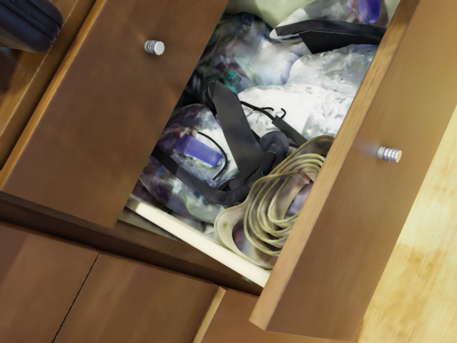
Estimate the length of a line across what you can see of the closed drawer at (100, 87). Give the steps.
True span ≈ 12.1 cm
Edges: (58, 66), (167, 122)
Apparent span = √((167 - 58)² + (122 - 66)²) = 123 px
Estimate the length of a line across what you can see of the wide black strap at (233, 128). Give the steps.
True span ≈ 2.9 cm
Edges: (223, 133), (248, 122)
Apparent span = √((248 - 223)² + (133 - 122)²) = 27 px
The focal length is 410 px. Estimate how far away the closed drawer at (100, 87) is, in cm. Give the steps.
Depth = focal length · true span / apparent span = 410 · 12.1 / 123 = 40.3 cm
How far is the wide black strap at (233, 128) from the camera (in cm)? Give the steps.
Depth = focal length · true span / apparent span = 410 · 2.9 / 27 = 44.0 cm
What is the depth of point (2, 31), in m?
0.312
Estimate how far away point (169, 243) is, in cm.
51.8
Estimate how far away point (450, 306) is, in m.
1.059
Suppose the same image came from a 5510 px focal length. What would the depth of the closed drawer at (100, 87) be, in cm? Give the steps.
Depth = focal length · true span / apparent span = 5510 · 12.1 / 123 = 542.0 cm
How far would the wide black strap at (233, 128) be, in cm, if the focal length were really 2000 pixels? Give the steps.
Depth = focal length · true span / apparent span = 2000 · 2.9 / 27 = 214.8 cm
